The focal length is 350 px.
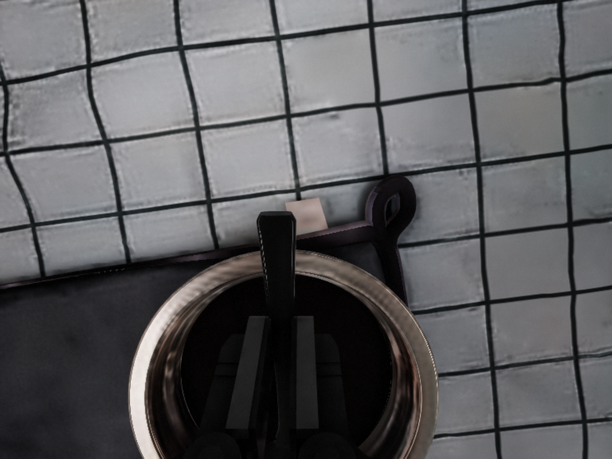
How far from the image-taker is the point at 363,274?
0.475 feet

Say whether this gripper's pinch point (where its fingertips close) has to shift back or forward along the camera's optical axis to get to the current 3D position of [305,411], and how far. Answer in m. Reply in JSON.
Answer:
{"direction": "back", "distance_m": 0.028}

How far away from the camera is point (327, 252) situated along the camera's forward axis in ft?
0.599

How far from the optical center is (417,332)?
14.8 cm

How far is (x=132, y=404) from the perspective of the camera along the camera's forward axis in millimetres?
150

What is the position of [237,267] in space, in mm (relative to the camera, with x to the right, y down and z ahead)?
(-28, 16, 144)

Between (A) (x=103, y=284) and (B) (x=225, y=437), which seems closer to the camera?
(B) (x=225, y=437)

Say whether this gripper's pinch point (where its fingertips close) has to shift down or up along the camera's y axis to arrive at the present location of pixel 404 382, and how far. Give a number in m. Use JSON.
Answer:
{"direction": "down", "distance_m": 0.033}

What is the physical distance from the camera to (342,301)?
6.73 inches

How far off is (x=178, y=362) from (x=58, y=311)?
0.073 m

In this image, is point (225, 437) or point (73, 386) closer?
point (225, 437)

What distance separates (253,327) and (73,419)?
0.526 ft

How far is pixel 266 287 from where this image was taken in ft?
0.331

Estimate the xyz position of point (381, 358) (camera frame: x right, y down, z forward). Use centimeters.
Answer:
(3.7, 6.4, 17.4)

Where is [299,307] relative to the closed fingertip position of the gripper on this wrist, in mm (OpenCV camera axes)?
(4, 0, 62)

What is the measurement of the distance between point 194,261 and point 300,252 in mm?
70

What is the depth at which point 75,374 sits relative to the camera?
0.189 metres

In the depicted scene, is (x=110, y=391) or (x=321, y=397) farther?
(x=110, y=391)

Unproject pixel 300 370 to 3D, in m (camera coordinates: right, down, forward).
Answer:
(-0.002, 0.036, 0.091)

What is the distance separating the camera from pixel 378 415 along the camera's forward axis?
177mm

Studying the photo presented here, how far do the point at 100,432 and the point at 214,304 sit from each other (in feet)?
0.340

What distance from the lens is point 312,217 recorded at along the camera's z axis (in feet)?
0.602

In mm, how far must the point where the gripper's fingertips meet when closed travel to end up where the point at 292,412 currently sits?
28

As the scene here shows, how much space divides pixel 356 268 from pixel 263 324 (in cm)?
5.4
